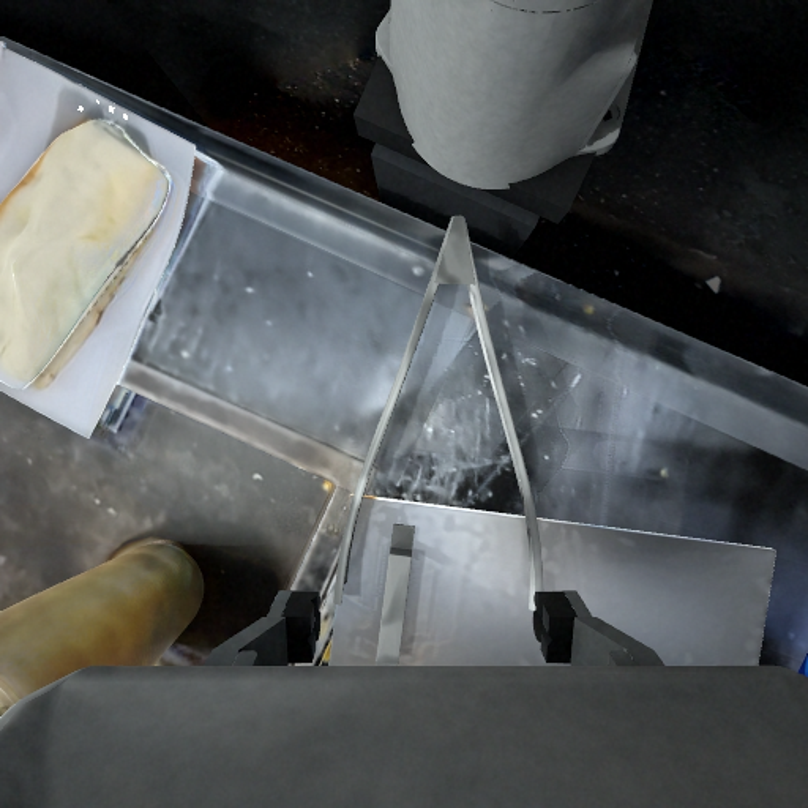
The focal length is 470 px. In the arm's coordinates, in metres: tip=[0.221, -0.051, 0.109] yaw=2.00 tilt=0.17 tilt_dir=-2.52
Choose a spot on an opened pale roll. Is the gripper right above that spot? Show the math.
Opened pale roll: pixel (54, 207)
Where the gripper would land: (423, 496)
Offset right in the image ≈ -0.260 m
Offset up in the image ≈ 0.209 m
Image right, in the arm's axes = (cos(yaw), sin(yaw)) = (cos(2.00), sin(2.00)) = (-0.416, 0.909)
Image up, in the arm's axes = (-sin(yaw), cos(yaw)) = (-0.909, -0.416)
Move = offset right × image right + offset up × image up = -0.260 × (-0.416, 0.909) + 0.209 × (-0.909, -0.416) = (-0.082, -0.323) m
Goal = tip + move = (0.221, -0.051) + (-0.082, -0.323) = (0.139, -0.374) m
Distance to move = √((-0.082)² + (-0.323)²) = 0.333 m
Lined up (within 0.02 m)? 0.333 ≥ 0.02, so no
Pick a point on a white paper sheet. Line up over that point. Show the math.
White paper sheet: pixel (65, 390)
Where the gripper would land: (423, 496)
Offset right in the image ≈ -0.267 m
Offset up in the image ≈ 0.079 m
Image right, in the arm's axes = (cos(yaw), sin(yaw)) = (cos(2.00), sin(2.00)) = (-0.416, 0.909)
Image up, in the arm's axes = (-sin(yaw), cos(yaw)) = (-0.909, -0.416)
Move = offset right × image right + offset up × image up = -0.267 × (-0.416, 0.909) + 0.079 × (-0.909, -0.416) = (0.039, -0.276) m
Goal = tip + move = (0.221, -0.051) + (0.039, -0.276) = (0.260, -0.327) m
Distance to move = √(0.039² + (-0.276)²) = 0.279 m
Lined up to begin with (within 0.02 m)? 0.279 ≥ 0.02, so no
